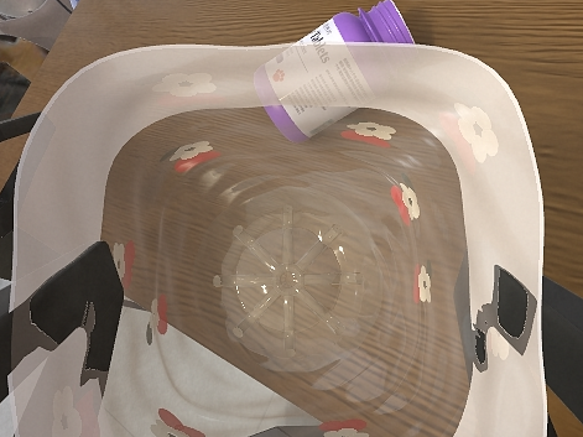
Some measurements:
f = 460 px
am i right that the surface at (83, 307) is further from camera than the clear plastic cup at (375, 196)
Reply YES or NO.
NO

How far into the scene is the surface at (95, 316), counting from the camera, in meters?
From the lens, the surface at (95, 316) is about 0.076 meters away.

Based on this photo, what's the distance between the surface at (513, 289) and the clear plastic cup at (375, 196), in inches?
The 3D distance between the surface at (513, 289) and the clear plastic cup at (375, 196) comes to 2.5 inches.

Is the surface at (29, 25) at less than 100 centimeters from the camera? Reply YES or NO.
NO

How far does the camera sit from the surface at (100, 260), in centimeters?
The z-distance from the camera to the surface at (100, 260) is 7.8 centimeters.

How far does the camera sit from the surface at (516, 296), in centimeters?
The camera is separated from the surface at (516, 296) by 6.1 centimeters.

